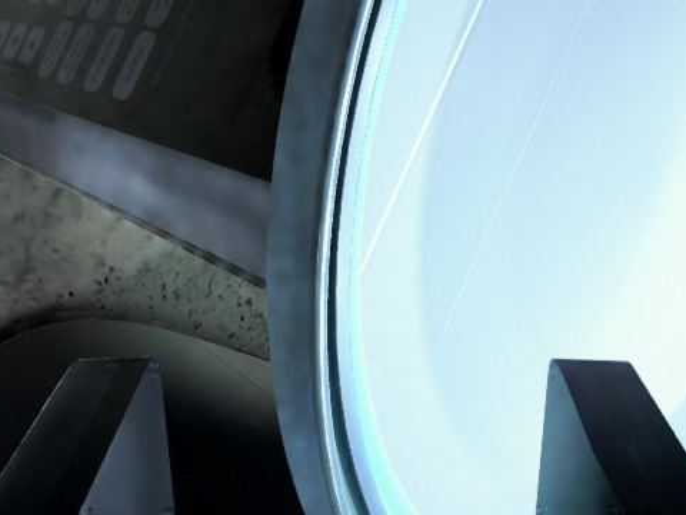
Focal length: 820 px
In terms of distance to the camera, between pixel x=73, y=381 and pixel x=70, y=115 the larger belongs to pixel x=70, y=115.
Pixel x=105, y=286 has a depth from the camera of 41.5 cm.
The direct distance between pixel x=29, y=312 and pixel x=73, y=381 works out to 34.8 cm.
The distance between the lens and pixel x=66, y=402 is 6.7 cm.
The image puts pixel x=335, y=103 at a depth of 9.6 cm.
